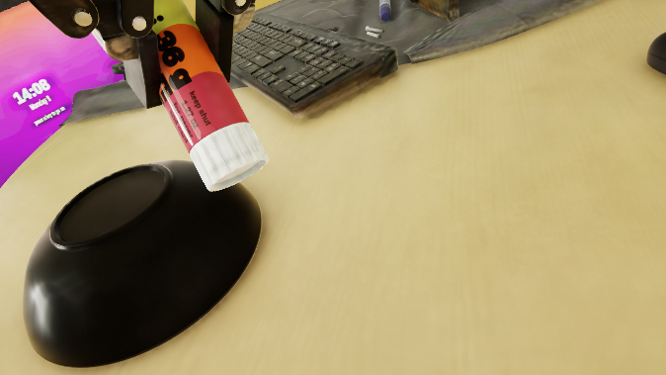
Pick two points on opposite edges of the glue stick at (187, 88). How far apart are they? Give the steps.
True size: about 2.9 cm
Edges: (162, 102), (222, 71)
Apparent size = sqrt((222 - 162)^2 + (102 - 71)^2) = 68 px
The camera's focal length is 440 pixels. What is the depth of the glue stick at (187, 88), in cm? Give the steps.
Depth = focal length * true size / apparent size = 440 * 2.9 / 68 = 18.8 cm
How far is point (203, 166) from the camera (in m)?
0.182
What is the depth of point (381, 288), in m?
0.273
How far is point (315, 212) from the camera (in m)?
0.353
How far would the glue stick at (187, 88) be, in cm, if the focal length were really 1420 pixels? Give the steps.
Depth = focal length * true size / apparent size = 1420 * 2.9 / 68 = 60.6 cm
